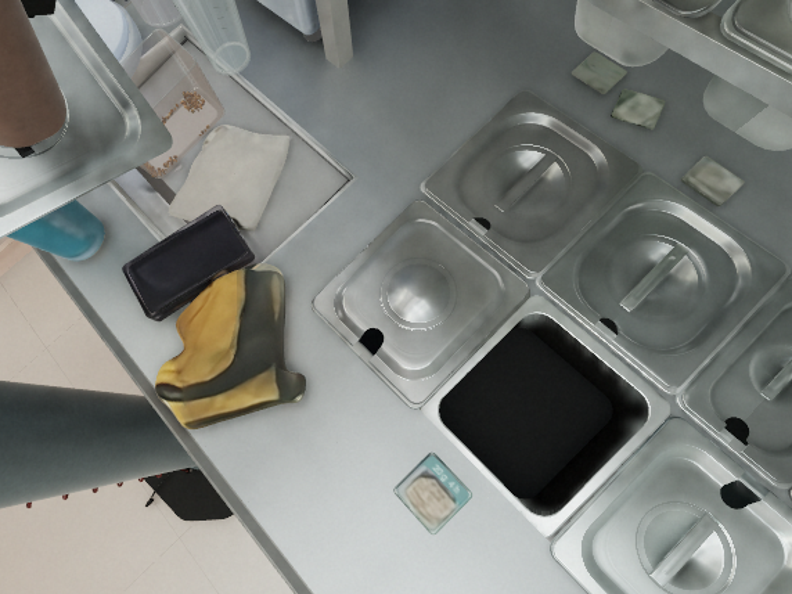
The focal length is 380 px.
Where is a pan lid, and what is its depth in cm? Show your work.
Location: (669, 273)
Endpoints: (617, 330), (712, 214)
Size in the image = sqrt((712 - 617)^2 + (330 - 214)^2) = 150 px
Actual size ≈ 15.3 cm
Distance = focal length * actual size / size in the image = 380 * 15.3 / 150 = 38.8 cm
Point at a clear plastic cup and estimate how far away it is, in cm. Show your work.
Location: (226, 51)
Endpoints: (198, 41), (239, 15)
Size in the image = sqrt((239 - 198)^2 + (41 - 15)^2) = 49 px
Actual size ≈ 5.7 cm
Distance = focal length * actual size / size in the image = 380 * 5.7 / 49 = 44.2 cm
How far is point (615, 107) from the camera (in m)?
0.424
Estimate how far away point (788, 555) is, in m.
0.320
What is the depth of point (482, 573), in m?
0.340
